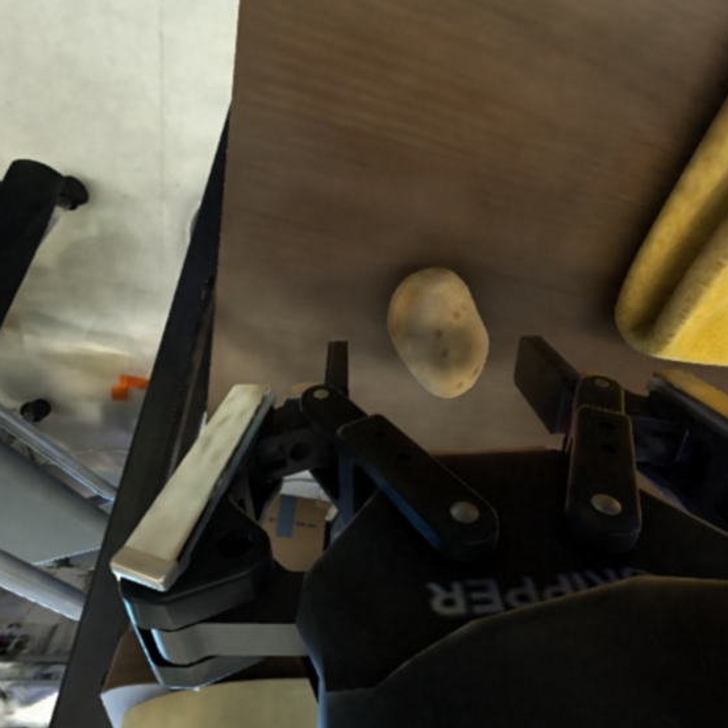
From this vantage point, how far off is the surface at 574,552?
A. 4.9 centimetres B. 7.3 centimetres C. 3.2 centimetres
B
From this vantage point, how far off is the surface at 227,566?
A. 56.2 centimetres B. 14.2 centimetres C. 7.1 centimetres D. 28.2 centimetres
C
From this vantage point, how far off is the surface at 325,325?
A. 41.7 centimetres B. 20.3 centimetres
B
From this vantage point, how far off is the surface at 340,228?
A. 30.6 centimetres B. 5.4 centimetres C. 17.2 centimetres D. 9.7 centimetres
C
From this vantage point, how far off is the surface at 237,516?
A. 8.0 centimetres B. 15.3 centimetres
A
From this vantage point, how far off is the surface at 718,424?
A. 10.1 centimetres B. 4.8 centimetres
A
